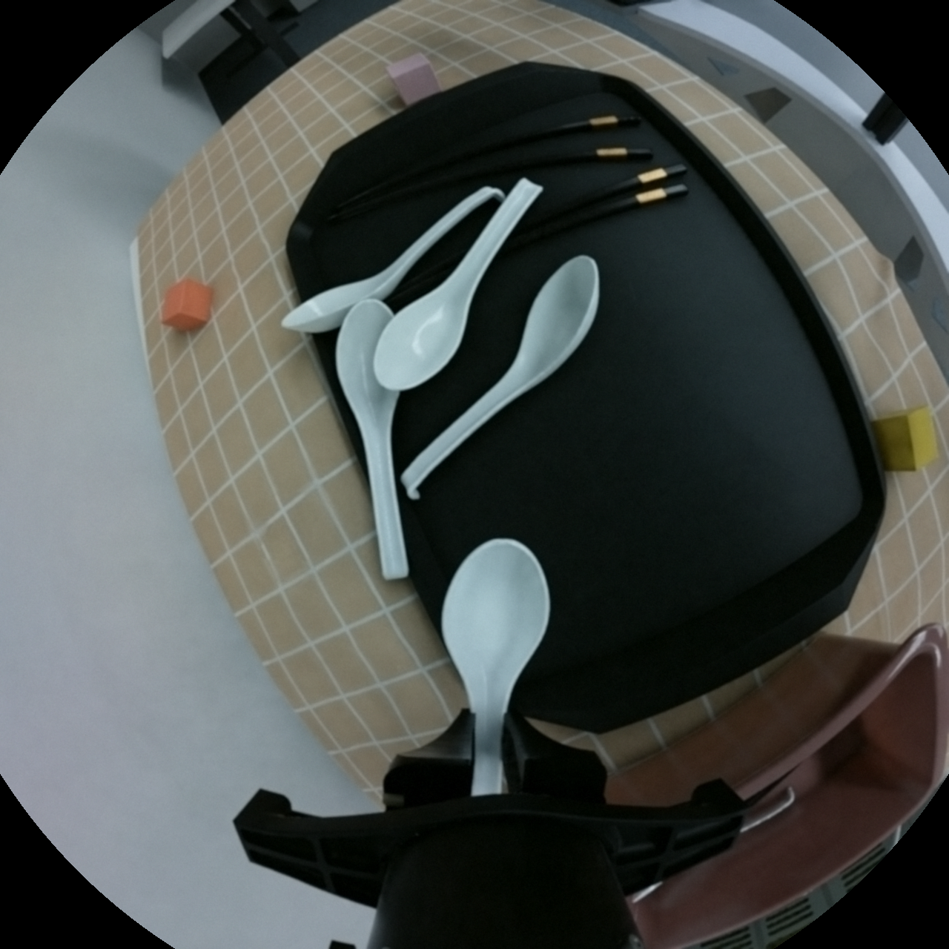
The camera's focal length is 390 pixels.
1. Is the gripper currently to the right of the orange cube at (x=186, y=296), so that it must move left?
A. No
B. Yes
B
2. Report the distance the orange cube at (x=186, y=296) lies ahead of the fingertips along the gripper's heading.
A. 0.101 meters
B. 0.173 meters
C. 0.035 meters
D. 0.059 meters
D
